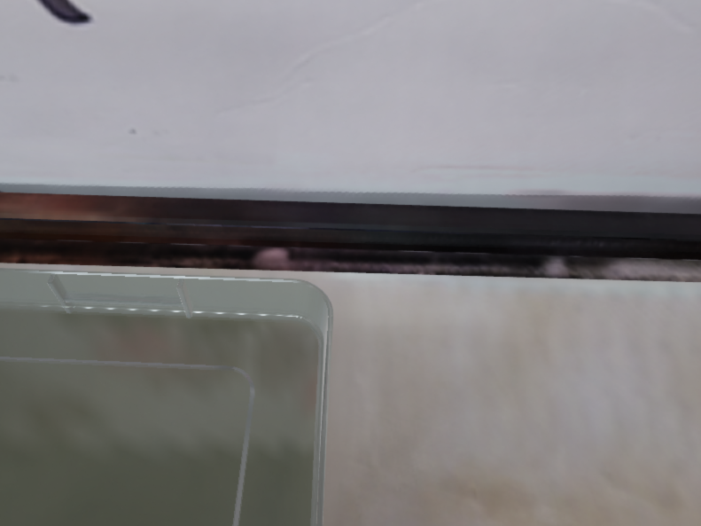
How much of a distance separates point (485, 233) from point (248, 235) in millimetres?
82

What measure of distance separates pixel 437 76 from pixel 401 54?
15 millimetres

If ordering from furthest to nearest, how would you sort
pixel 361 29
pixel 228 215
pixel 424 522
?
pixel 228 215, pixel 361 29, pixel 424 522

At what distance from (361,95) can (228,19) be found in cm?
4.7

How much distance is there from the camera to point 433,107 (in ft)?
0.596

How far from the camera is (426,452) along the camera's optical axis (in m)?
0.130

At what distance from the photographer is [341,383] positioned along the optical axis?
13.8 cm

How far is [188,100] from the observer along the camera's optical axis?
173mm

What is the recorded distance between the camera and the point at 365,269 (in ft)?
0.569

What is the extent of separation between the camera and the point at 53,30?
0.151m

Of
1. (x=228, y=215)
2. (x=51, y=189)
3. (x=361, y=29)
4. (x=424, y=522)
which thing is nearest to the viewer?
(x=424, y=522)

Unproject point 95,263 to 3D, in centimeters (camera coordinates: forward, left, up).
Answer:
(16.8, 8.2, 0.0)

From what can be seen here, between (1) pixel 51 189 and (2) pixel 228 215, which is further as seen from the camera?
(1) pixel 51 189

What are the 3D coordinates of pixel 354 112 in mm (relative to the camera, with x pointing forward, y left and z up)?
(181, -1, 51)

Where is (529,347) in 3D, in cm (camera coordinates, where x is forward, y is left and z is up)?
(14.7, -4.8, -2.3)

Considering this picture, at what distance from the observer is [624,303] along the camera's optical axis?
15.6cm

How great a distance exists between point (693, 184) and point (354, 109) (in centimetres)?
14.4

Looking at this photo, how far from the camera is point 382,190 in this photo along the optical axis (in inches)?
8.42

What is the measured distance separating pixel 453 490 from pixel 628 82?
0.140 meters

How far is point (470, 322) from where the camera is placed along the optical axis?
0.150 metres

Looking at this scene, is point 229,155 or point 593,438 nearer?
point 593,438

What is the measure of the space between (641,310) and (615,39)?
0.265ft

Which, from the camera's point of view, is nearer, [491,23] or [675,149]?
[491,23]
